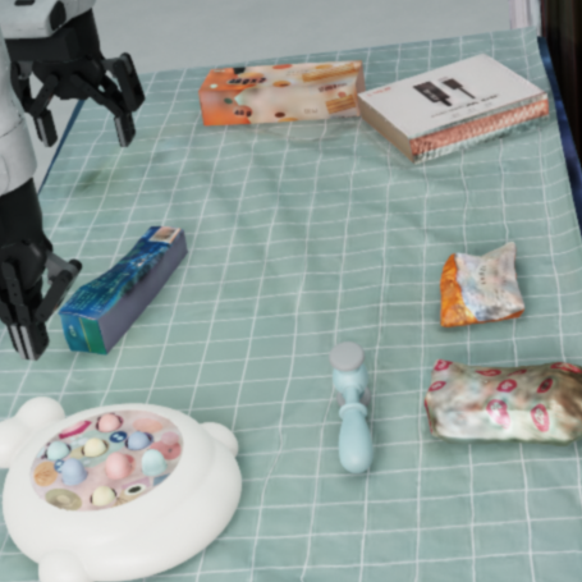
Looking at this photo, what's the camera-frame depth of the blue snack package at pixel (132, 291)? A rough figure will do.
1.5 m.
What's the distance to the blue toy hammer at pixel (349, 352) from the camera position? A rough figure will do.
1.3 m.
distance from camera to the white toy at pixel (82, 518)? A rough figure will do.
1.2 m.
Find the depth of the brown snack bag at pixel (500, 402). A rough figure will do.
1.3 m.
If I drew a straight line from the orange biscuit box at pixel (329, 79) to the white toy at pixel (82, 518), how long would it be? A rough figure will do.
0.9 m.
